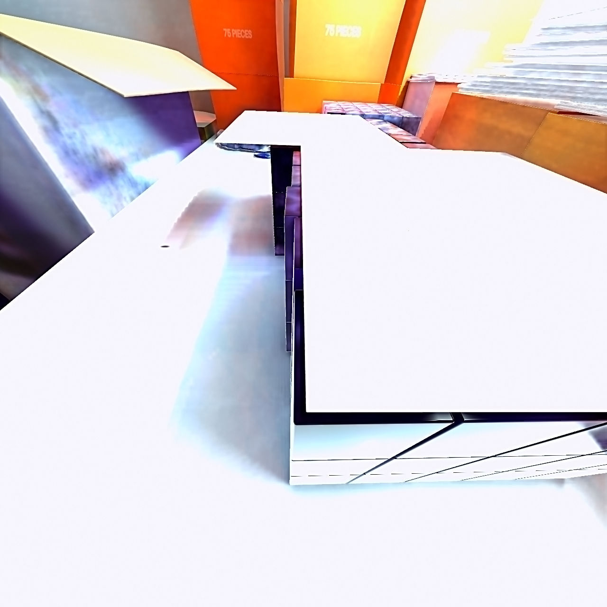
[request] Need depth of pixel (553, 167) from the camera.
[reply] 24.6 cm
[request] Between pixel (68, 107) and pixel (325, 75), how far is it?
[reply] 57.0 cm
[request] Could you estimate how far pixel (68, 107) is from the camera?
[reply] 34.2 cm
